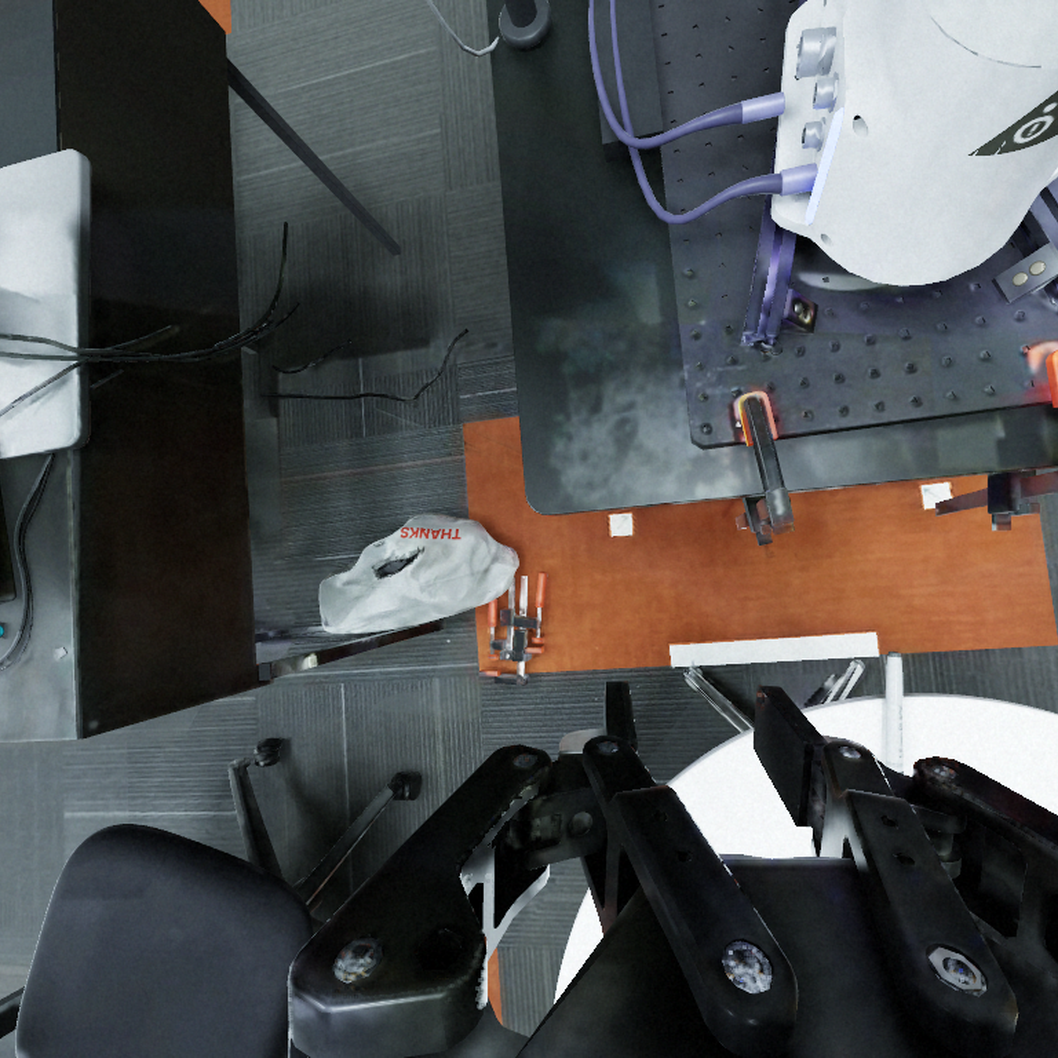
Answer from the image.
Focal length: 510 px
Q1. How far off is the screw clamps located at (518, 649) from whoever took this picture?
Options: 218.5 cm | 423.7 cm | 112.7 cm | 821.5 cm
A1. 112.7 cm

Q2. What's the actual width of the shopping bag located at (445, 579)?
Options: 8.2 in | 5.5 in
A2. 8.2 in

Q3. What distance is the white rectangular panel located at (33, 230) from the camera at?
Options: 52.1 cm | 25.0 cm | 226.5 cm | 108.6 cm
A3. 52.1 cm

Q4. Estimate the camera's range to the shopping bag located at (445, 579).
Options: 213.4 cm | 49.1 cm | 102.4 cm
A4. 102.4 cm

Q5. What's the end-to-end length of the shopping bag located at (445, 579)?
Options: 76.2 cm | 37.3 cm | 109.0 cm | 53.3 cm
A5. 37.3 cm

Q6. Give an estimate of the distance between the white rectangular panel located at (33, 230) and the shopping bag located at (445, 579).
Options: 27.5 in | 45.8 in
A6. 27.5 in

